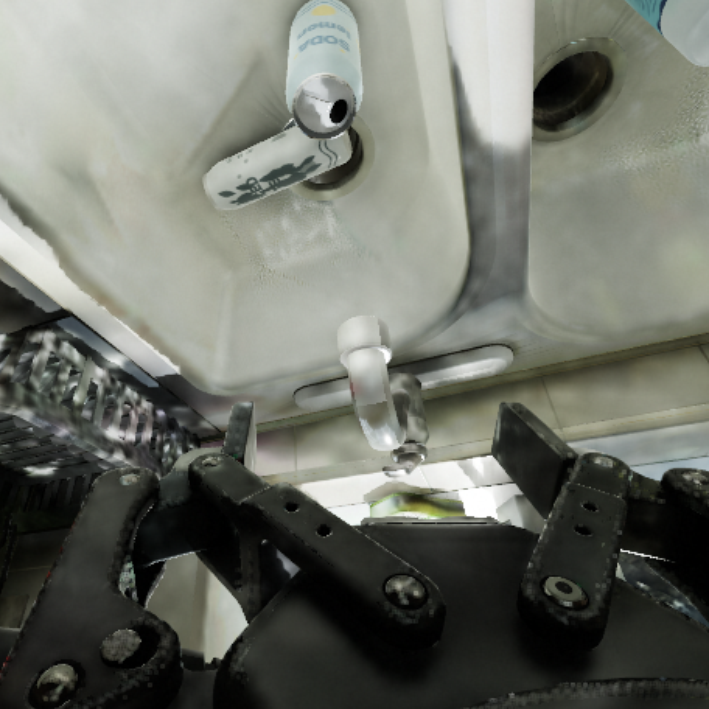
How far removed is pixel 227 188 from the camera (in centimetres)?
46.5

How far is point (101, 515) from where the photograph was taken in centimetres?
8.7

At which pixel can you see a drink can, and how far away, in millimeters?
[336, 103], 342 millimeters

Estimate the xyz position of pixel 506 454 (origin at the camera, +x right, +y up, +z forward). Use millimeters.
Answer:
(49, -34, 159)

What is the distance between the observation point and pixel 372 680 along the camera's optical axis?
6.3 centimetres

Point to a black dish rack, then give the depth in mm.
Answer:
[75,417], 394 mm

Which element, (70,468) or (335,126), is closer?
(335,126)

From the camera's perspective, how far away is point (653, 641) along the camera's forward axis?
0.075m

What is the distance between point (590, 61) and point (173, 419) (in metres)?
0.664

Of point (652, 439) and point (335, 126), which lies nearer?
point (335, 126)

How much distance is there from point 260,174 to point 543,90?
40.1cm

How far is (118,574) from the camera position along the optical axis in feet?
0.246

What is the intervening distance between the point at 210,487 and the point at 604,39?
2.017ft

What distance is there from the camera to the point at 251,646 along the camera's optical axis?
6.5 cm

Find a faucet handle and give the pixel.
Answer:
(417,454)

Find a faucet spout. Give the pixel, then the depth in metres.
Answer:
(369, 398), 0.245 metres

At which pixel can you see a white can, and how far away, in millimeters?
(293, 148), 445 millimeters

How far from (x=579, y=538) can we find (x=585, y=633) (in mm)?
20

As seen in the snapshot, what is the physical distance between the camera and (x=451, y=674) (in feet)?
0.214

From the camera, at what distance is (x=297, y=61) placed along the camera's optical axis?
33.4cm

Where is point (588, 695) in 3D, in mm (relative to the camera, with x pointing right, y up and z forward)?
(18, -28, 39)
